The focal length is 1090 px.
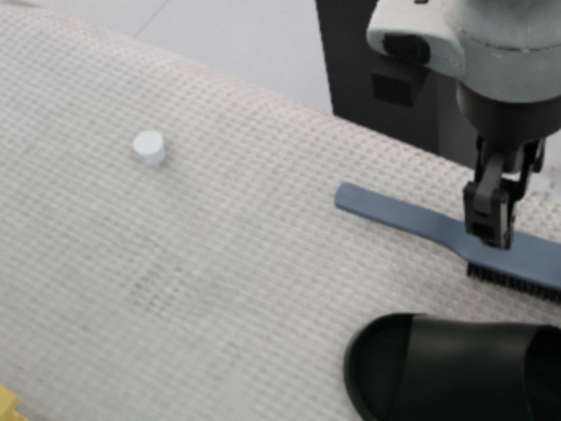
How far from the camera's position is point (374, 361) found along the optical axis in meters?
0.84

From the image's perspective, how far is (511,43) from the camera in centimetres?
59.5

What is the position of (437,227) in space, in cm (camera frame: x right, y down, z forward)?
(12.3, 1.3, 86.4)

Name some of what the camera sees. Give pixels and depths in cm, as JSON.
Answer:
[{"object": "black slipper", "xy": [540, 420], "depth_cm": 79.5}]

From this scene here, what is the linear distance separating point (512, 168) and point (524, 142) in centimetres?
2.4

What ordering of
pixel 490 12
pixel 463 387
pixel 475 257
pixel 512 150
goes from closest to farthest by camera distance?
1. pixel 490 12
2. pixel 512 150
3. pixel 463 387
4. pixel 475 257

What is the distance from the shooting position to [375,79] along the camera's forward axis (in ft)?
2.20

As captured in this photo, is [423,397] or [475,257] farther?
[475,257]

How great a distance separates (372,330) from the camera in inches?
33.29

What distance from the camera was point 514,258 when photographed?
2.769 feet

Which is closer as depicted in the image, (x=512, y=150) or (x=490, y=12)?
(x=490, y=12)

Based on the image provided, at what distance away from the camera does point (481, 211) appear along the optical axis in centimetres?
69.7

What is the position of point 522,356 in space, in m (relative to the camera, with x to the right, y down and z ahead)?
(0.163, 0.098, 0.753)

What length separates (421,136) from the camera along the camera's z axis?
1201 mm

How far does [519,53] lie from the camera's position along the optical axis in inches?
23.62

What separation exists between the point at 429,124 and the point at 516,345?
0.45m

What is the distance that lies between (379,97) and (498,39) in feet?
0.34

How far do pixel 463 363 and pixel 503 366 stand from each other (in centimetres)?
2.9
